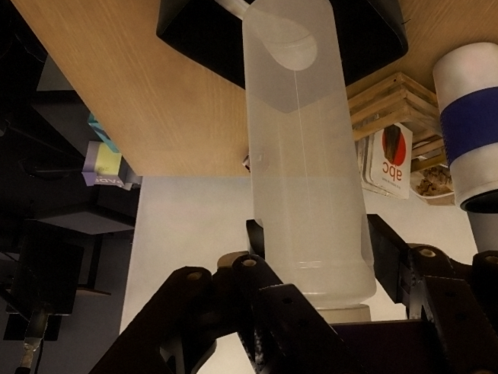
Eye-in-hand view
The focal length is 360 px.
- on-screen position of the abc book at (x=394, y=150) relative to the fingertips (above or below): Above.
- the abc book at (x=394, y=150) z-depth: 0.482 m.
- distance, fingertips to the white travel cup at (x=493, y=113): 0.268 m.
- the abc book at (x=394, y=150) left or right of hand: Right.
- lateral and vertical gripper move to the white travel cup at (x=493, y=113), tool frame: Right 0.203 m; up 0.038 m.
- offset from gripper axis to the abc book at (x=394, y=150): Right 0.181 m; down 0.026 m.
